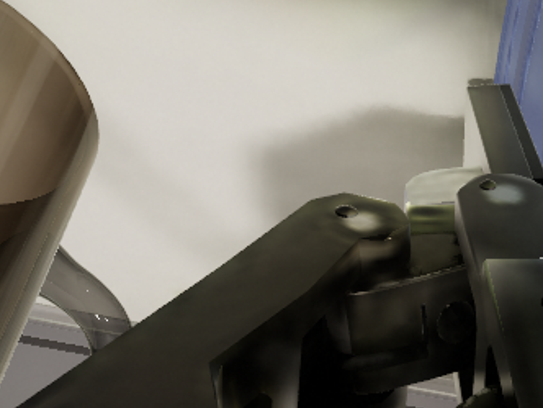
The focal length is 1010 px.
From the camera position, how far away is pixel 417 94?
17.3 cm

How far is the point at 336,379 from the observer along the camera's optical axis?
4.92 inches

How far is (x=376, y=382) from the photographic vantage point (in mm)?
123

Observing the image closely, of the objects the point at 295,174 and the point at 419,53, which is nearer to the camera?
the point at 419,53

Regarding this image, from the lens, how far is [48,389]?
0.10 meters

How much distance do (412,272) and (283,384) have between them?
2.2cm

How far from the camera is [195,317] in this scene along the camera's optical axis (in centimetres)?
10.3

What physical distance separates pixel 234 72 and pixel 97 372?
9.0 centimetres

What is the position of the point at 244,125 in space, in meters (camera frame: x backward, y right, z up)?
(-0.188, -0.005, 0.015)

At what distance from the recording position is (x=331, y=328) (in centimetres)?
12.2

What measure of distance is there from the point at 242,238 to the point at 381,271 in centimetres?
10.1

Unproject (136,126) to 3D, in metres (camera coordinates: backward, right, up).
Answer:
(-0.194, -0.025, 0.015)

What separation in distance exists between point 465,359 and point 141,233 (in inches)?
4.36

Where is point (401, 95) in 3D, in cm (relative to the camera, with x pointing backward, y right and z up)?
(-17.4, 2.3, 1.9)

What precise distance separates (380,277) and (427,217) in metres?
0.01

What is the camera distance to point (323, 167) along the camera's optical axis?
194 millimetres

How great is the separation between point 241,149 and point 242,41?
0.094 ft

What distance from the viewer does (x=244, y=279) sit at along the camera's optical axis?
0.11 metres

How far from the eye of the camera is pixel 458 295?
121 mm
